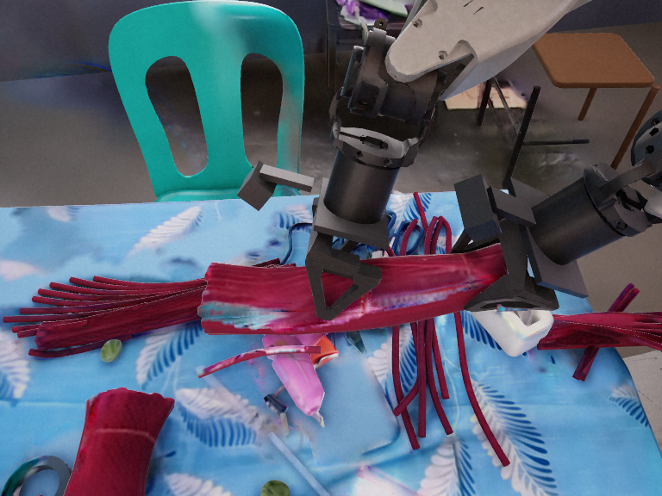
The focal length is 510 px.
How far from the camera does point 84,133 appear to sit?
203.0 cm

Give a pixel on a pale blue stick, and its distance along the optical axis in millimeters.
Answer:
(320,491), 464 millimeters

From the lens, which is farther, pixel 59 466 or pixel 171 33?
pixel 171 33

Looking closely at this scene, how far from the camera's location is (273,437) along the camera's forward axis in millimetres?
496

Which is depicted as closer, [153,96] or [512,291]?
[512,291]

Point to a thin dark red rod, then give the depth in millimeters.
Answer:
[483,419], 505 millimeters

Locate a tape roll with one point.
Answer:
(28, 472)

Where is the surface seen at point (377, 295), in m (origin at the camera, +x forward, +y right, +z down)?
(0.486, 0.044, 0.045)

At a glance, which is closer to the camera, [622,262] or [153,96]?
[622,262]

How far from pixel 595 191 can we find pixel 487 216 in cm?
8.0

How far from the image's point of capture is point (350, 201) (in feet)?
1.450

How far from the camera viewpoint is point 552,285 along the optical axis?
1.340 ft

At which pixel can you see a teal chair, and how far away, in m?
(230,24), 1.039 m

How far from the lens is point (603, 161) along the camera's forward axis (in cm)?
190.8

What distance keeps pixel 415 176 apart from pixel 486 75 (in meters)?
1.428

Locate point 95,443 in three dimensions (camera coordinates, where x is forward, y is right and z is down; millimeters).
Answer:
(444, -204, 170)

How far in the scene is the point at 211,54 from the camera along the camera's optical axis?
3.522 ft

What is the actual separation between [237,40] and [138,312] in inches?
27.22

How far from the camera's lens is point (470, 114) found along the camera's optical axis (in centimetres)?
210.8

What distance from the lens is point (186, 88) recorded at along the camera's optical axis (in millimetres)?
2247

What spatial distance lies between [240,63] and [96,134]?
1.200 metres
